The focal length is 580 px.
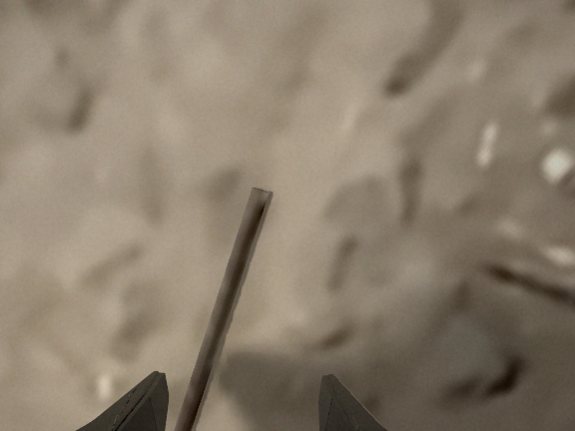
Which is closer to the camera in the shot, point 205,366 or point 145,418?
point 145,418

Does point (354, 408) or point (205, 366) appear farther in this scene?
point (205, 366)

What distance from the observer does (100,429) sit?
3.91 inches

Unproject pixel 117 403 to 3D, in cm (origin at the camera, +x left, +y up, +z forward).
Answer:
(3.4, -3.7, 11.3)

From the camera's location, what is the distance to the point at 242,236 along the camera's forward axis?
0.508 feet

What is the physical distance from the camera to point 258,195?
0.152m

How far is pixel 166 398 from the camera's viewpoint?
0.142 m

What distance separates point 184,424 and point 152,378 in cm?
4.0

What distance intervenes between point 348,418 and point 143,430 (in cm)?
4.2

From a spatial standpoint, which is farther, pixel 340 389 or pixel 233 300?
pixel 233 300

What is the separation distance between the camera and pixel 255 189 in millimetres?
153

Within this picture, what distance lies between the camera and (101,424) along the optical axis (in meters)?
0.102

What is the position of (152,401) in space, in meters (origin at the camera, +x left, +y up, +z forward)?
(0.029, -0.040, 0.123)

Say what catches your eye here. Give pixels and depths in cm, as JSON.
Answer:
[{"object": "thin brown rod", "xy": [189, 418], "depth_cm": 16.5}]

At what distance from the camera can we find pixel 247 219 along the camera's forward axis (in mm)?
154

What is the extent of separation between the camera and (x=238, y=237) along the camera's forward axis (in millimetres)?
156
